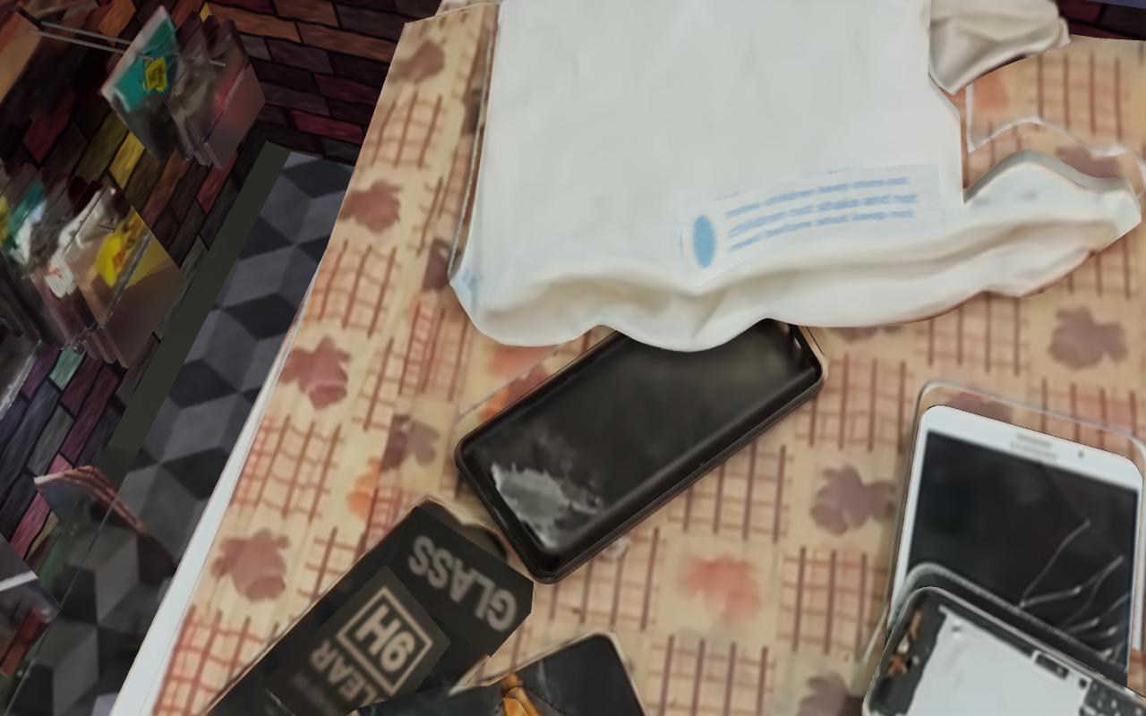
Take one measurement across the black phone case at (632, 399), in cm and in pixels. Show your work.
Real size ≈ 8.8 cm
Edges: (594, 345), (692, 484)
Apparent size = √((692 − 594)² + (484 − 345)²) = 170 px
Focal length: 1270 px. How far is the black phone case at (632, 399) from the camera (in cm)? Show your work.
Distance = focal length × real size / apparent size = 1270 × 8.8 / 170 = 65.7 cm
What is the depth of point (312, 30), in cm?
139.9
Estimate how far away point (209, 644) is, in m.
0.586
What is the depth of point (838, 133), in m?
0.665
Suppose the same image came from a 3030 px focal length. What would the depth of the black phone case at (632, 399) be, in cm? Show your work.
Distance = focal length × real size / apparent size = 3030 × 8.8 / 170 = 156.8 cm
